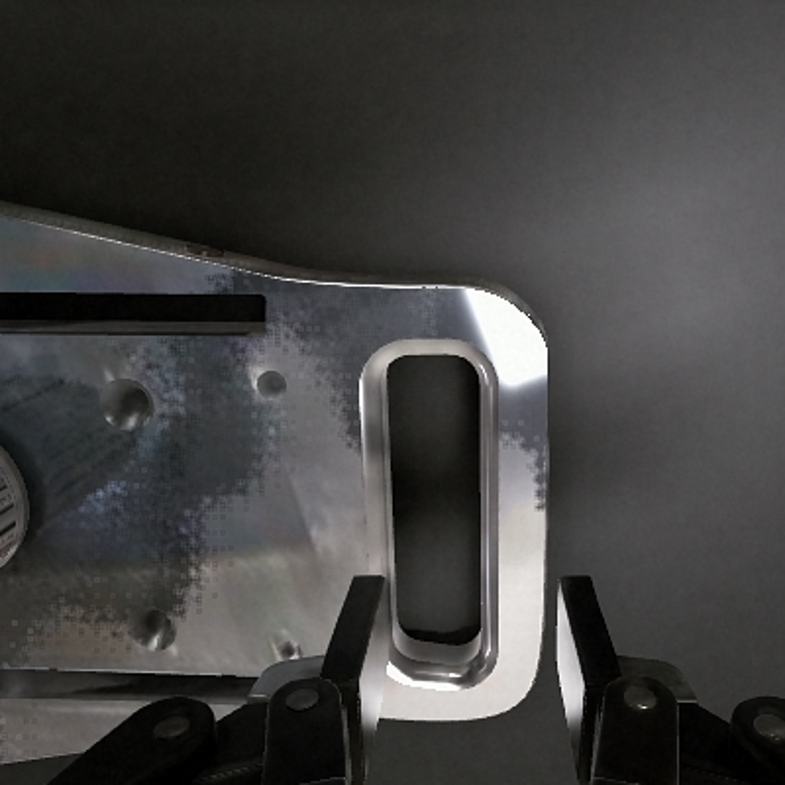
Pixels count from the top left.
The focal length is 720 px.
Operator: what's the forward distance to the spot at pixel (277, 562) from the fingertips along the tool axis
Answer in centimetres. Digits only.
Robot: 3.9
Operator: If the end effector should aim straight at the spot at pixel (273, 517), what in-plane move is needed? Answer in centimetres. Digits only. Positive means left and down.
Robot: [5.4, -0.4]
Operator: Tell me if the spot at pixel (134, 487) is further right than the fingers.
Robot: No
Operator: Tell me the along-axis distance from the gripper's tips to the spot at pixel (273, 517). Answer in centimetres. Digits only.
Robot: 3.9
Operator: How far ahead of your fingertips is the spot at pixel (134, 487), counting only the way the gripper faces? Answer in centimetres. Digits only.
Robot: 4.0
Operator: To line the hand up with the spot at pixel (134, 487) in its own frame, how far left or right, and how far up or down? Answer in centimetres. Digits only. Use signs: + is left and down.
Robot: [9.1, -1.2]
